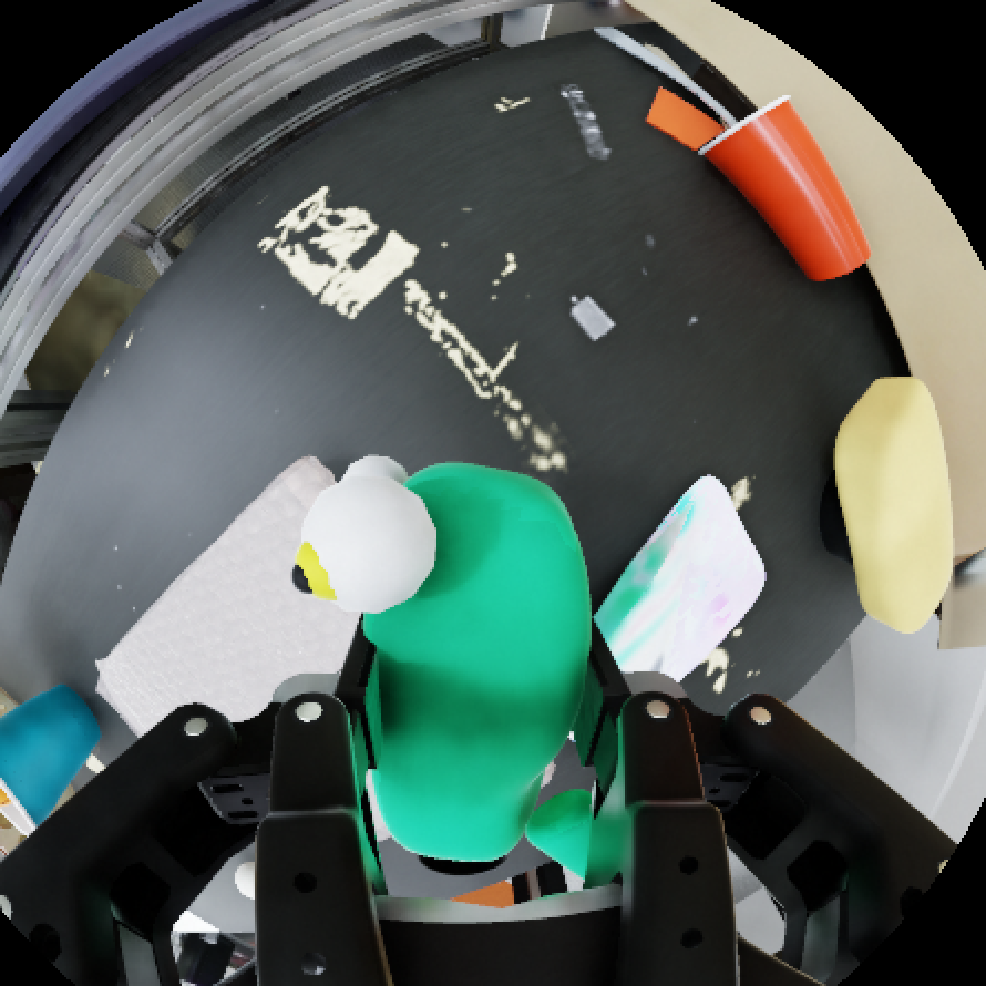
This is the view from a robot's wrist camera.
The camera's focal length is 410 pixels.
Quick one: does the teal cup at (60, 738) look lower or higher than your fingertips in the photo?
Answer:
lower
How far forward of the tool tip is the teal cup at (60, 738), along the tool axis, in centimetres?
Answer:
2.4 centimetres
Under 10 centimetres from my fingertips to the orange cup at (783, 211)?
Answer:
no
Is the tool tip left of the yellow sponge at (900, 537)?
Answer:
yes
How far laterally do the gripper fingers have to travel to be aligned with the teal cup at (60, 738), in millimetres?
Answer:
left by 312 millimetres
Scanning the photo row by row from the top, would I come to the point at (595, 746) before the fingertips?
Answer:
no
